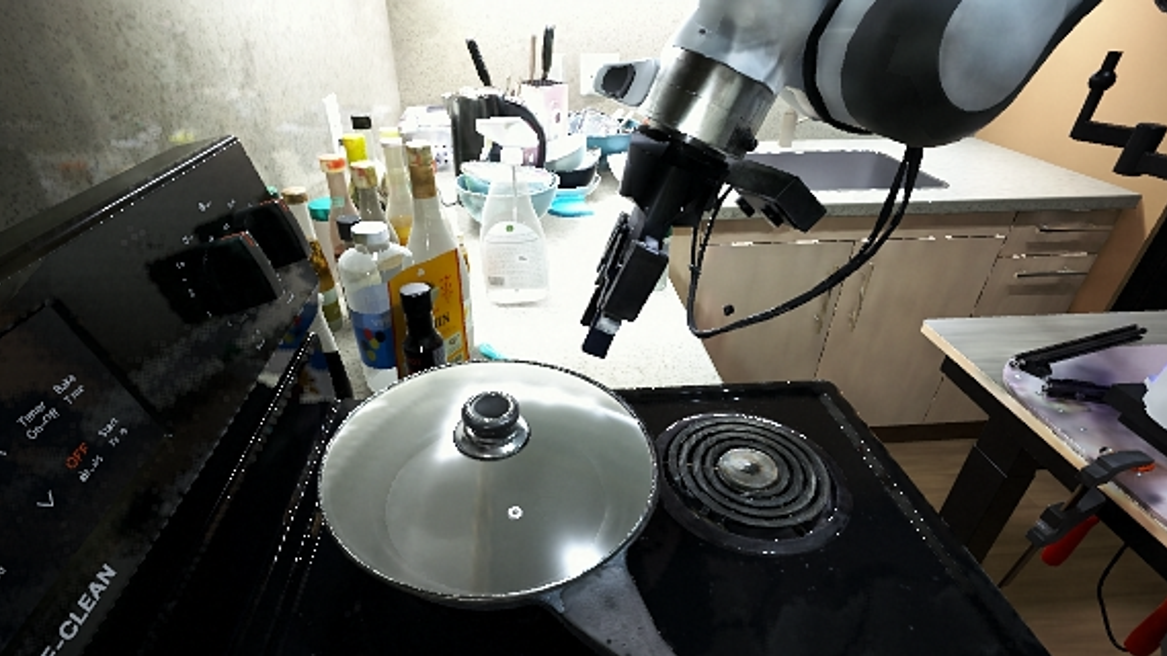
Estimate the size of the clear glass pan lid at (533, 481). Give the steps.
True span: about 25.8 cm
Edge pixels: (315, 481), (655, 481)
Span in the image = 655 - 315 = 340 px
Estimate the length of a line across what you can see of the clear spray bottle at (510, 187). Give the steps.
True span: about 27.4 cm
Edge pixels: (506, 119), (517, 301)
Span in the image = sqrt((517 - 506)^2 + (301 - 119)^2) = 182 px
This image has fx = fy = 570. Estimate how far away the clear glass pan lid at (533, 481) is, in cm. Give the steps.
Depth = focal length * true span / span in the image = 570 * 25.8 / 340 = 43.3 cm
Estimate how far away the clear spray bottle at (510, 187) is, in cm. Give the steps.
Depth = focal length * true span / span in the image = 570 * 27.4 / 182 = 85.8 cm
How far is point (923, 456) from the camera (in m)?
1.912
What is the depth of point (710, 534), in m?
0.492
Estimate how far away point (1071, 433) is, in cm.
74.4
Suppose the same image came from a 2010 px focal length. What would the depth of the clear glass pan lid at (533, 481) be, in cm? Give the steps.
Depth = focal length * true span / span in the image = 2010 * 25.8 / 340 = 152.5 cm
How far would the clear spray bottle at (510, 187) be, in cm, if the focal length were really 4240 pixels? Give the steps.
Depth = focal length * true span / span in the image = 4240 * 27.4 / 182 = 638.3 cm
